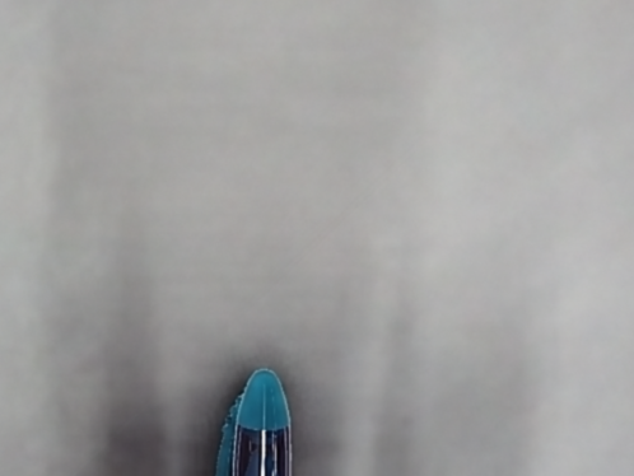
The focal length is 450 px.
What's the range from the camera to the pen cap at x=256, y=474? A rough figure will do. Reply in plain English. Close to 3 inches.
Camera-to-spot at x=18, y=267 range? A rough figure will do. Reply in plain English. Looks like 3 inches.
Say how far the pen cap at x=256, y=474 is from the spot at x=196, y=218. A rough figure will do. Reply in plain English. Around 2 inches.
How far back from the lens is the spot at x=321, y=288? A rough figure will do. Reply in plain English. Somewhere near 4 inches.
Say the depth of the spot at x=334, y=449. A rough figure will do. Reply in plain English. Its depth is about 4 inches.
